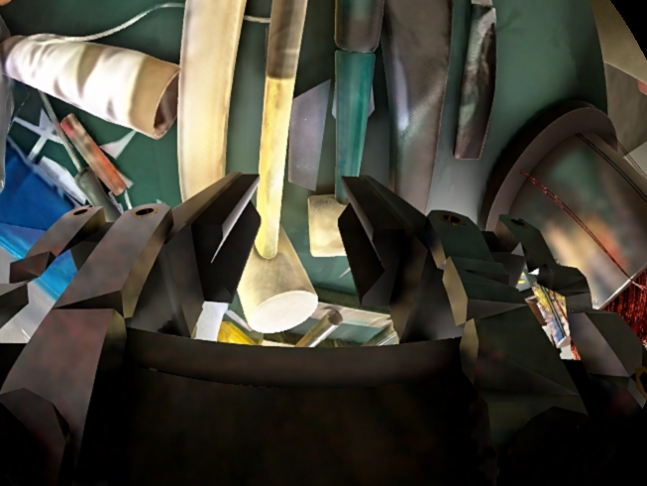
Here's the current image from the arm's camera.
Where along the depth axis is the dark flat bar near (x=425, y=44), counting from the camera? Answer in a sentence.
The camera's distance to the dark flat bar near (x=425, y=44) comes out to 0.108 m.
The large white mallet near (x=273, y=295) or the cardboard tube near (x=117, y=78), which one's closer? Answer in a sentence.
The nearer to the camera, of the cardboard tube near (x=117, y=78) and the large white mallet near (x=273, y=295), is the cardboard tube.
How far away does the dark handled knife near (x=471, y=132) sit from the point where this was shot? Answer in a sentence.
The z-distance from the camera to the dark handled knife near (x=471, y=132) is 0.162 m.
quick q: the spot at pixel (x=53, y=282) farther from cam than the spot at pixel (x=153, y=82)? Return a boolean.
True
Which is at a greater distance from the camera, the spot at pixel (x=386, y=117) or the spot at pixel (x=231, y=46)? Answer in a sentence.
Of the two, the spot at pixel (x=386, y=117) and the spot at pixel (x=231, y=46), the farther is the spot at pixel (x=386, y=117).
